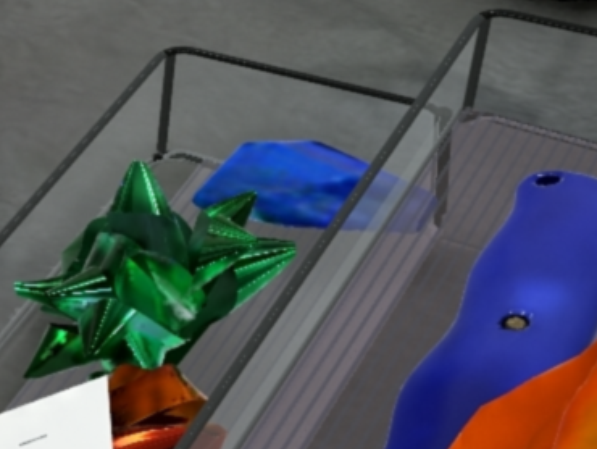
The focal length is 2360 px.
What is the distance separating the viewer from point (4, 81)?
622 millimetres

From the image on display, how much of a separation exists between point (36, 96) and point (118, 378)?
158mm

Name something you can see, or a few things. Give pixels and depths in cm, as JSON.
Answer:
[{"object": "green gift bow", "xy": [126, 296], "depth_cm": 49.6}]

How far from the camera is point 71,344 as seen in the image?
0.501m

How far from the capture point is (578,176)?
0.503 metres

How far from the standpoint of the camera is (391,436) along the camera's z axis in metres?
0.440

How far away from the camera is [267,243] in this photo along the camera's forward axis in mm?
509

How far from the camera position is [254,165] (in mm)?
565

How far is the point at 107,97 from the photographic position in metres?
0.615

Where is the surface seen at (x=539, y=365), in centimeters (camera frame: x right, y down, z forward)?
(4.6, 2.7, 45.1)

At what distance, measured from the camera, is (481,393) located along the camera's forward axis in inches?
17.49

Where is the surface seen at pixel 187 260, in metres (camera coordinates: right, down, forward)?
(-0.024, 0.008, 0.517)
